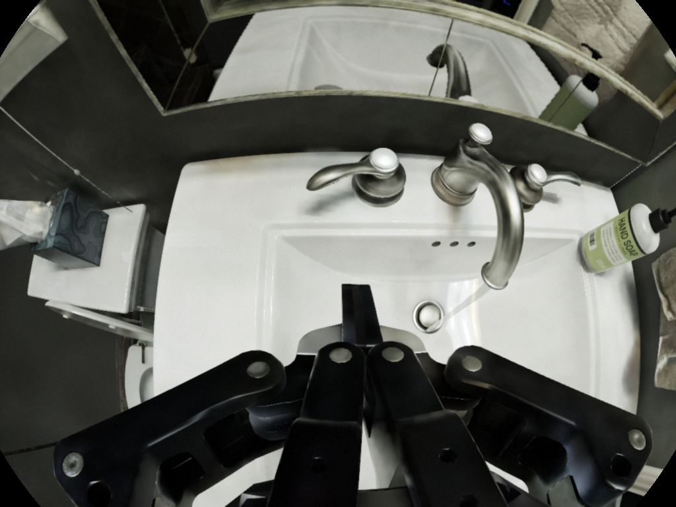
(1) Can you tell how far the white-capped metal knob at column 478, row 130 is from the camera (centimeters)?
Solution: 22.5 cm
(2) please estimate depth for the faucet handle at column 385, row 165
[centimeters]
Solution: 26.0 cm
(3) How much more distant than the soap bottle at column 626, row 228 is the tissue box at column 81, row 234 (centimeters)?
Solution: 14.1 cm
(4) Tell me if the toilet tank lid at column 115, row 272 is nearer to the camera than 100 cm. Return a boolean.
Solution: true
